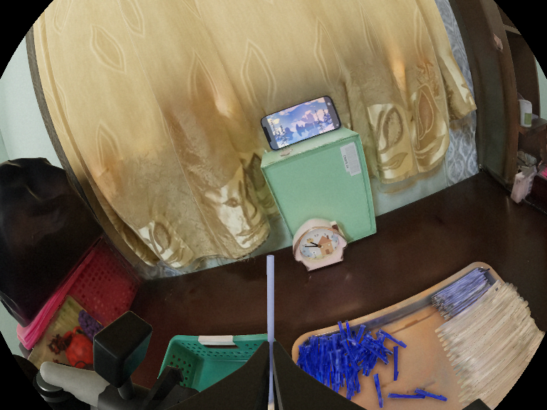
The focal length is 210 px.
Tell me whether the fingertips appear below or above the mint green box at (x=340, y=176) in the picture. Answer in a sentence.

The fingertips appear below the mint green box at (x=340, y=176) in the picture.

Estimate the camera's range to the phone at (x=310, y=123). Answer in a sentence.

The phone at (x=310, y=123) has a depth from the camera of 41.3 centimeters.

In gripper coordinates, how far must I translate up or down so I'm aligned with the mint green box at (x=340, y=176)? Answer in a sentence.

For the arm to point straight at the mint green box at (x=340, y=176), its up/down shift in the gripper frame is 12.9 centimeters up.

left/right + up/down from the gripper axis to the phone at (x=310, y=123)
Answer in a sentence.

To center the phone at (x=310, y=123) on the tool axis, the gripper moves 8.1 centimeters to the right and 24.5 centimeters up.

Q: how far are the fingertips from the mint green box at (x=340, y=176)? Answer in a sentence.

Measured at the fingertips, my distance to the mint green box at (x=340, y=176) is 35.9 centimeters.

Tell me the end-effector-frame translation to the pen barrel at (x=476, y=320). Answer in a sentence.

The TCP reaches the pen barrel at (x=476, y=320) after a tool-frame translation of 29.9 centimeters to the right, 9.7 centimeters down and 7.6 centimeters forward.

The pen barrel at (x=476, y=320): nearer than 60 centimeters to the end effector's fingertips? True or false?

true

